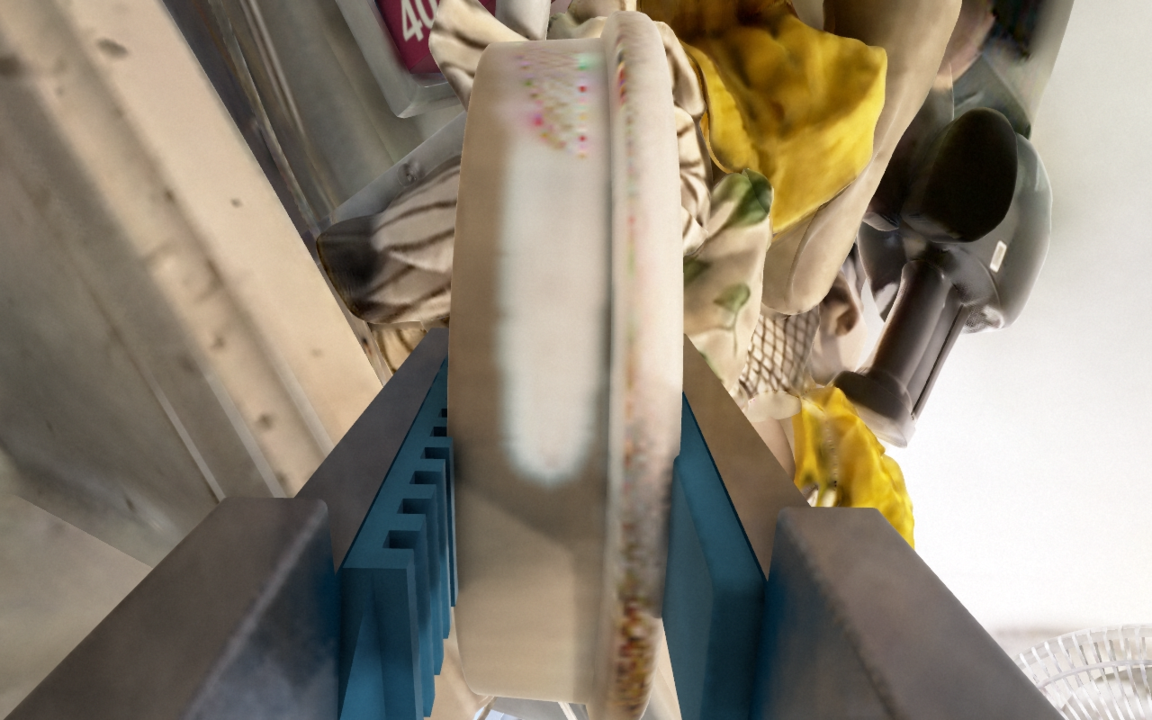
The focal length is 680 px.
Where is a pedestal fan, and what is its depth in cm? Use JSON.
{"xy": [1098, 693], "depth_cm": 59.8}
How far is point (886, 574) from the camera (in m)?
0.033
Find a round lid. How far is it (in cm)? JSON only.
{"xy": [610, 256], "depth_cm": 5.9}
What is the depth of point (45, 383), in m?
0.270
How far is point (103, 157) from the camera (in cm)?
21.2
